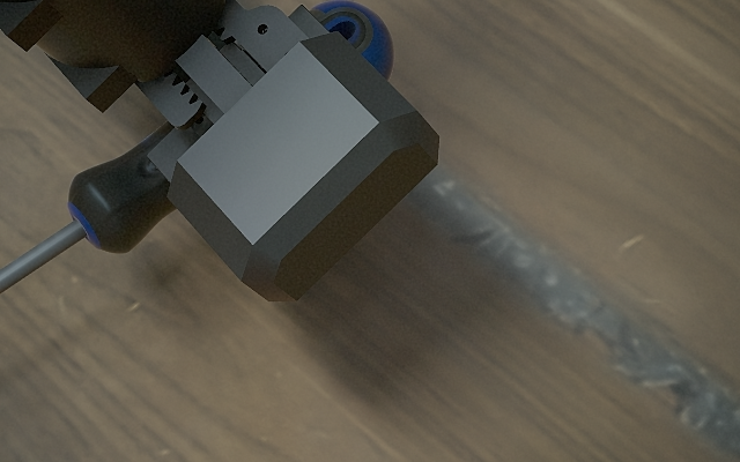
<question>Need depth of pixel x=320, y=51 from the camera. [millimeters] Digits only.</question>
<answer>508</answer>
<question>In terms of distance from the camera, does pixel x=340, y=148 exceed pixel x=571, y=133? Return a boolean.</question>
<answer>False</answer>
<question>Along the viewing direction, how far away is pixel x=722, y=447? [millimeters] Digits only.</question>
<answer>594</answer>
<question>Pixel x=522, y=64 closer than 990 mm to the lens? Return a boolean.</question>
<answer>True</answer>
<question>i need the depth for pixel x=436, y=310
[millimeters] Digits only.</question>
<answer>624</answer>
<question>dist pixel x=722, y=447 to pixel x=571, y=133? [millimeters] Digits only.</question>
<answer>123</answer>
